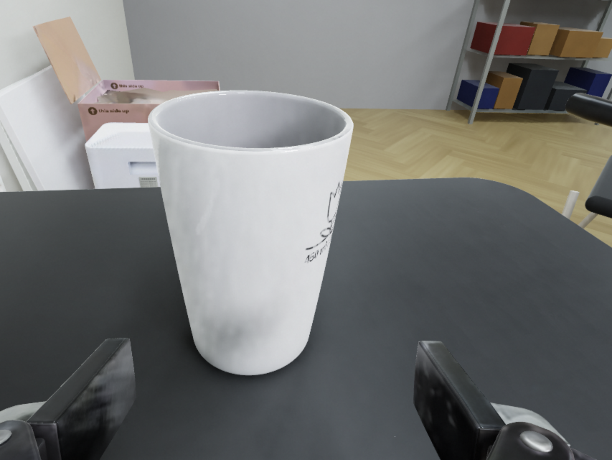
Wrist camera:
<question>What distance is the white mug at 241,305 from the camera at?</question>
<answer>About 169 millimetres.</answer>
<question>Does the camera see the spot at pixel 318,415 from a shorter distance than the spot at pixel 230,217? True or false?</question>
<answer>False.</answer>
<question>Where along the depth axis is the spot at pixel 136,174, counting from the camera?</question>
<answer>About 1154 millimetres.</answer>
